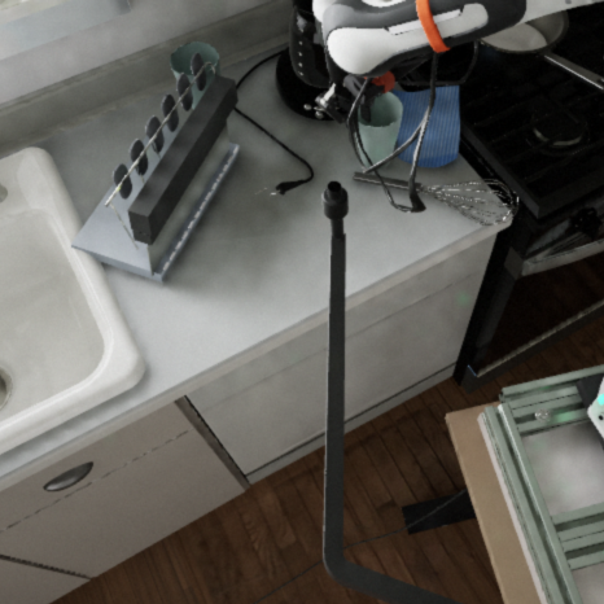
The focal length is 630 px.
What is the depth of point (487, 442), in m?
1.067
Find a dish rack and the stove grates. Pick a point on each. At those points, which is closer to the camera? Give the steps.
Dish rack: at (160, 179), depth ~ 98.8 cm
Stove grates: at (594, 183), depth ~ 111.2 cm
Comparison: 98.8 < 111.2
Answer: dish rack
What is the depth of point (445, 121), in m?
1.178
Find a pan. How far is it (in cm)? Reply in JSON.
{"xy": [520, 66], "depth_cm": 116.3}
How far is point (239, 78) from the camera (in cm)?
129.1
